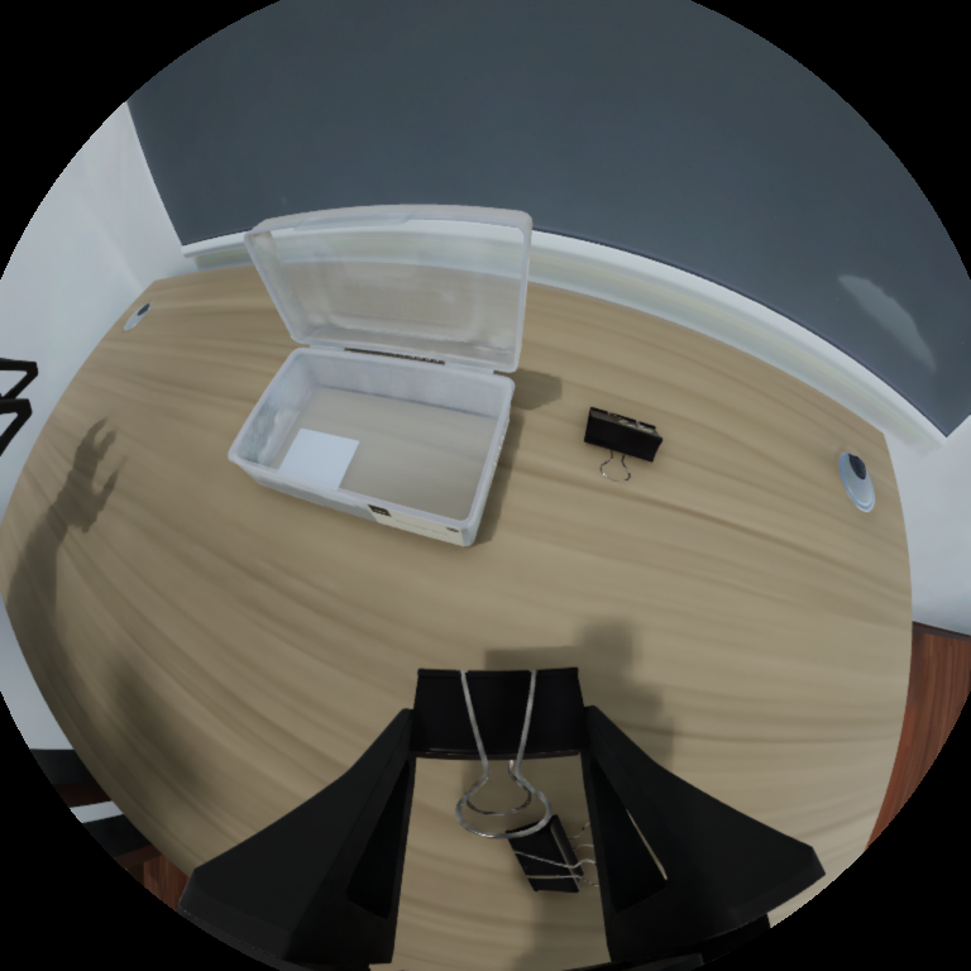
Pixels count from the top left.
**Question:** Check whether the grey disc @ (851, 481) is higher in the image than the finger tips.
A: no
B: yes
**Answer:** B

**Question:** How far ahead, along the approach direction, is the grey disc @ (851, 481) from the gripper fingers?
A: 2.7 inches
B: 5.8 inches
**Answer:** B

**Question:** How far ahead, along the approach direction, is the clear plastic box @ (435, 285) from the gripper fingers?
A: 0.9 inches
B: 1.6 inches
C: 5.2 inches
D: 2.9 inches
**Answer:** C

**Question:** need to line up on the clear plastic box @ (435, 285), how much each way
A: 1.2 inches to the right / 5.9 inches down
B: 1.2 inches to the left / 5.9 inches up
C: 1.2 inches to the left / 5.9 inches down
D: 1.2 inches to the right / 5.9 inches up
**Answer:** B

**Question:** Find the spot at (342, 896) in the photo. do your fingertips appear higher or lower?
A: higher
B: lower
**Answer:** A

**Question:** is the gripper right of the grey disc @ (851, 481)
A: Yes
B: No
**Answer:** B

